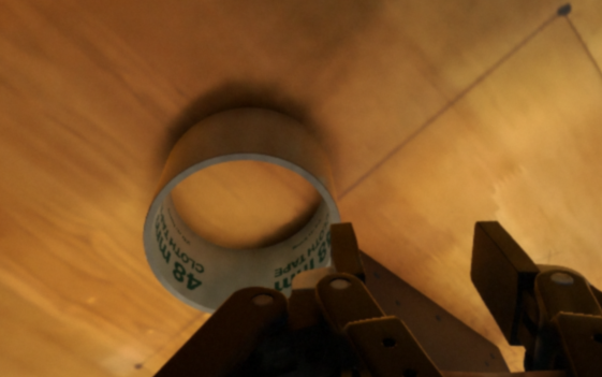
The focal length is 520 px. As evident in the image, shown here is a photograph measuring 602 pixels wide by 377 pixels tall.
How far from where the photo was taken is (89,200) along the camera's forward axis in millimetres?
264

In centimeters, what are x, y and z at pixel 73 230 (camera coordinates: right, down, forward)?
(-11.9, 2.2, 27.2)

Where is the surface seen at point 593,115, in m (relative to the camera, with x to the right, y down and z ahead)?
(0.147, -0.037, 0.256)

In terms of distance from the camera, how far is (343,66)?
0.777 ft

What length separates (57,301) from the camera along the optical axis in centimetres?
29.5

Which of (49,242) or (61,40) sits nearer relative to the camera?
(61,40)

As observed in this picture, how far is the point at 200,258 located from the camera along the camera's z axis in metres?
0.264

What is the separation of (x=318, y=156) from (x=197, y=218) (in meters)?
0.080

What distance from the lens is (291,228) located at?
0.917ft

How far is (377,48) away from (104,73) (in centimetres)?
12.3

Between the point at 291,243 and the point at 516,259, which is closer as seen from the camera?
the point at 516,259

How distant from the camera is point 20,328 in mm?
303

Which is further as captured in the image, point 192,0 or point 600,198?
point 600,198

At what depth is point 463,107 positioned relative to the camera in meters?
0.250

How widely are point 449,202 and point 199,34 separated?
15.4 centimetres

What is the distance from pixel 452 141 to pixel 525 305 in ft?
0.466

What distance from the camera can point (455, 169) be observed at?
10.52 inches
